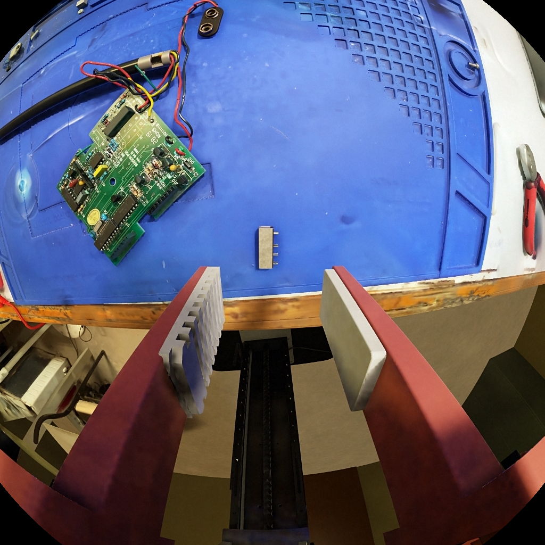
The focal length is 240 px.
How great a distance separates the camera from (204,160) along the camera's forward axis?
112 millimetres

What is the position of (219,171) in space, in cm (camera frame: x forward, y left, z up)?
(11.5, 2.8, 5.3)

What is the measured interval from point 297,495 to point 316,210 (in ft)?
1.538

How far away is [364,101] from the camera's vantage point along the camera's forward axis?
0.327 ft

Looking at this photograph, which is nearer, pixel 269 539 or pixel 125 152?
pixel 125 152

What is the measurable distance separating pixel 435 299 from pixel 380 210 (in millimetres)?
86

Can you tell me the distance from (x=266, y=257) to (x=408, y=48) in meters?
0.165

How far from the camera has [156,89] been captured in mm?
89

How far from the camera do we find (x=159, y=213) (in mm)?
118

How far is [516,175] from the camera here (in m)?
0.112

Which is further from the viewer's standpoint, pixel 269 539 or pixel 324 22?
pixel 269 539

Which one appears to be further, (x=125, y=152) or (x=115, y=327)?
(x=115, y=327)

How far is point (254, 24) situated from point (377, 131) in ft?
0.309

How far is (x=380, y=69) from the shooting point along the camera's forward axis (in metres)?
0.090

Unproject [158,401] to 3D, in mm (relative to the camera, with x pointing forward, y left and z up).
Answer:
(32, 18, -21)

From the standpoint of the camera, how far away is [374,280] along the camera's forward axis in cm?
14.1

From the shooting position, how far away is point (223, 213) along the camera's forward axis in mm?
124
